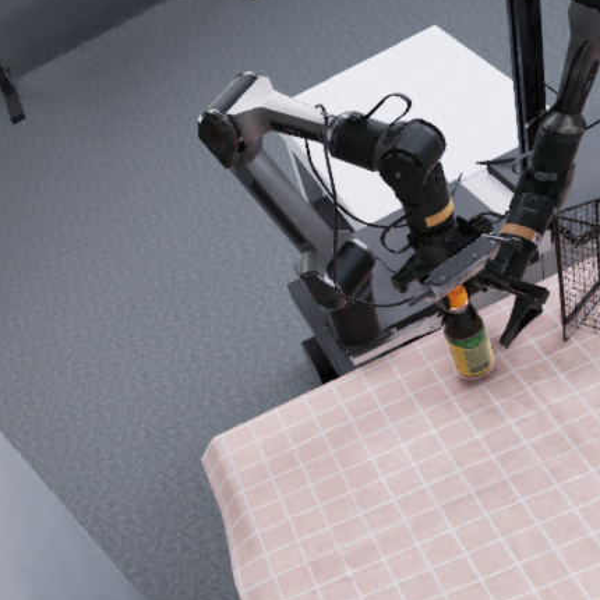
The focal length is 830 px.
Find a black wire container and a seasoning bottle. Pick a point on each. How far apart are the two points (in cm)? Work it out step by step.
Black wire container: pixel (565, 338), depth ≈ 118.0 cm
Seasoning bottle: pixel (458, 321), depth ≈ 112.5 cm
Difference in the image plane ≈ 17.2 cm
Depth difference = 118.0 - 112.5 = 5.5 cm
Total distance = sqrt(difference in the image plane^2 + depth difference^2) = sqrt(17.2^2 + 5.5^2) = 18.1 cm
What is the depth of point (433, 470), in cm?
113.9
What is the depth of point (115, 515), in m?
2.30
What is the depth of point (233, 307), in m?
2.65
